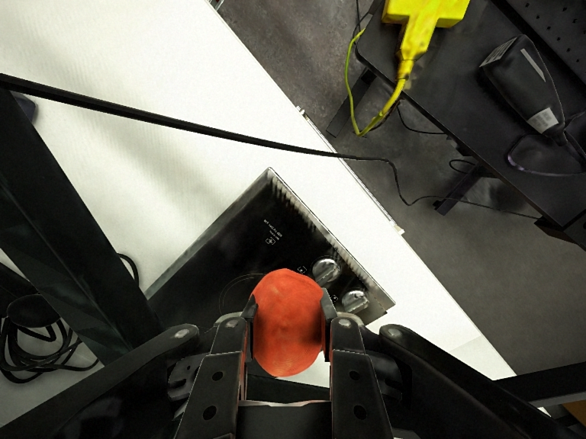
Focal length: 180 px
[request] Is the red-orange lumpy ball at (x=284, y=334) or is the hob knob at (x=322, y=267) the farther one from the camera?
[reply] The hob knob is the farther one.
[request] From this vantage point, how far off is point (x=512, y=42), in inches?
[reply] It's roughly 10.3 inches from the lens.
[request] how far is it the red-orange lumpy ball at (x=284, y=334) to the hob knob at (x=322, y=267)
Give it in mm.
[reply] It comes to 190 millimeters.
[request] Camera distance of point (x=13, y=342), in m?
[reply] That's 0.281 meters.
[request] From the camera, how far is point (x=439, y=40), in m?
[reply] Depth: 0.292 meters.
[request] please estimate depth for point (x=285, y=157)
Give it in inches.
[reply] About 9.0 inches.
